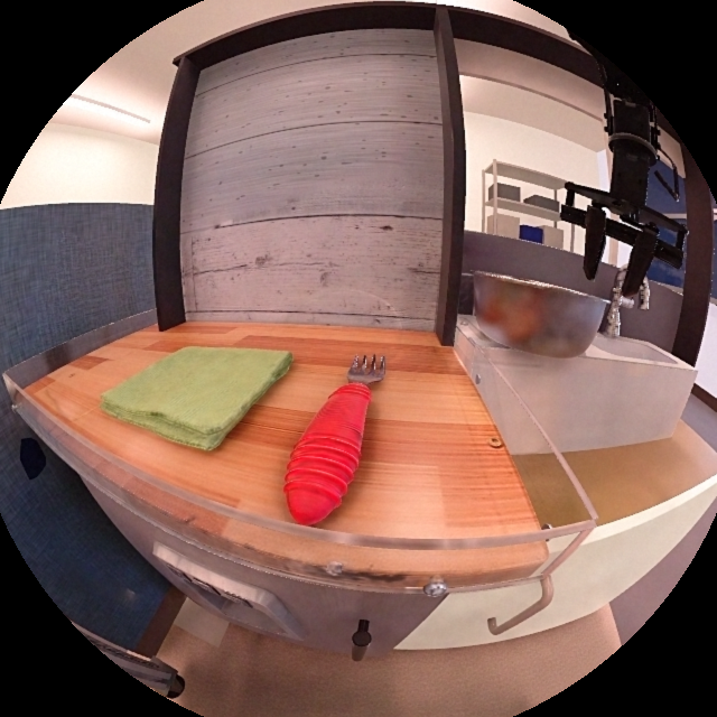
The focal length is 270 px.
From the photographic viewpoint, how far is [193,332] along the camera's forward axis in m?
0.267

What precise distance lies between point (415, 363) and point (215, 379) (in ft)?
0.446

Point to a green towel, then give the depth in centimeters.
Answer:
(195, 392), 12.6 centimeters

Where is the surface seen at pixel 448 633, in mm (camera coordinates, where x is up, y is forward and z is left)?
(-343, 195, -112)

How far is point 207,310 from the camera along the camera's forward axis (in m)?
0.304

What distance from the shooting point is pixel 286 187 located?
23.9 centimetres

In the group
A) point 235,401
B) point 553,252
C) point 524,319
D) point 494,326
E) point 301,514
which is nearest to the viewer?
point 301,514

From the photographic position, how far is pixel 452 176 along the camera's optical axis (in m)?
0.182

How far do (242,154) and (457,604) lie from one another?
494 millimetres

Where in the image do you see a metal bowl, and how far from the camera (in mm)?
(520, 328), 148 mm

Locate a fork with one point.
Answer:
(335, 426)

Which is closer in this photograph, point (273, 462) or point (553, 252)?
point (273, 462)

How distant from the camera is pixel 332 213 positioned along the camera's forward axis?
24.5cm

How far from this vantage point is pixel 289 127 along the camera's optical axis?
211 millimetres

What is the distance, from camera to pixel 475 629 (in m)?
0.185

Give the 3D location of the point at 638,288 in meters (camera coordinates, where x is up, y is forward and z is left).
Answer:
(0.045, 0.101, -0.179)

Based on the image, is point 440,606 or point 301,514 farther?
point 440,606

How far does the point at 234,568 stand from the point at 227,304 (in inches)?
10.94

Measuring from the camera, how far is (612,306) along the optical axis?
0.731 feet

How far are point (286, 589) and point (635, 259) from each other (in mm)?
305
